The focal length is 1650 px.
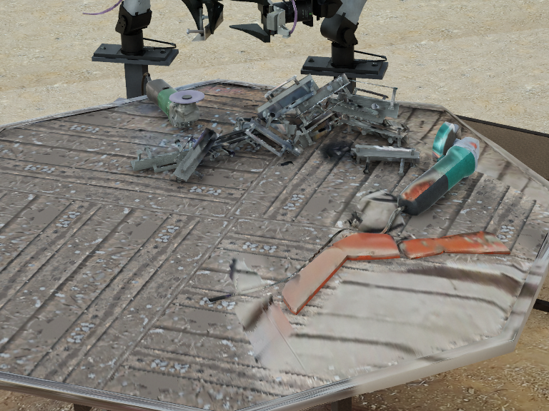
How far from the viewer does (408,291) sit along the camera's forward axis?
3.46 metres

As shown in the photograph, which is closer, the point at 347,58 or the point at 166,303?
the point at 166,303

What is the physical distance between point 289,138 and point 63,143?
1.890 feet

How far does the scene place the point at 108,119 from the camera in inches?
169.45

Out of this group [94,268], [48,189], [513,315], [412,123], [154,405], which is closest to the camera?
[154,405]

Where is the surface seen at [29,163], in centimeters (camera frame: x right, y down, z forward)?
(-60.5, -10.5, 407.9)

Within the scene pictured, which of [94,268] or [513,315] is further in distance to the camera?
[94,268]

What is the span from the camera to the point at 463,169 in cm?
385.1

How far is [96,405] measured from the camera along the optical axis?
3.16 metres

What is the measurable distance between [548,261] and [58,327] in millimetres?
1060

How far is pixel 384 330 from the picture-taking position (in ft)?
10.90

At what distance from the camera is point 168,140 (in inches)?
164.26

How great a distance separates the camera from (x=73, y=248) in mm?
3674

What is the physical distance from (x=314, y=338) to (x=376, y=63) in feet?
4.43

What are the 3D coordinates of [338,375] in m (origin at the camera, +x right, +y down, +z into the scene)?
(0.124, 0.330, 3.191)

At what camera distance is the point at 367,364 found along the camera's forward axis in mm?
3223

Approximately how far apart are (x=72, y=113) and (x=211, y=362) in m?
1.29
